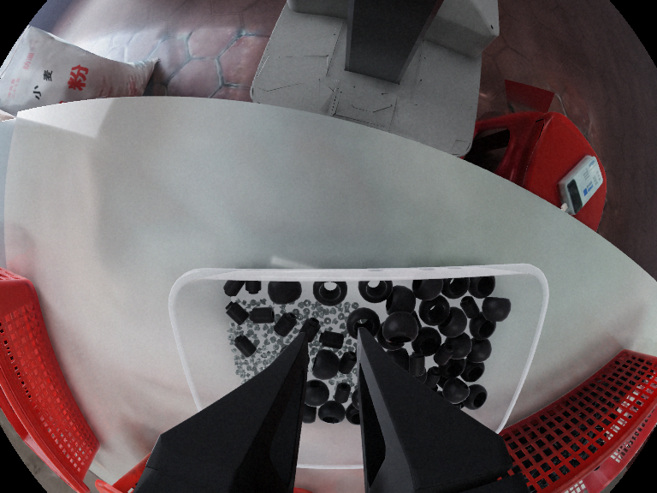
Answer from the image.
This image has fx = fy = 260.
depth to the point at (556, 124) (centimeters): 31.4
true distance the black ring at (321, 297) to the point at (556, 124) (centimeters): 54.1
the black cylinder at (335, 339) camera distance (centimeters): 13.0
greater camera distance (the black ring at (321, 297), the point at (257, 98)): point at (257, 98)
depth to the point at (322, 400) (centimeters): 13.2
range to the point at (441, 63) (centimeters): 44.3
true distance the point at (441, 63) to the black cylinder at (335, 339) (centimeters): 61.4
distance the point at (446, 305) to the point at (322, 400) (centimeters): 8.8
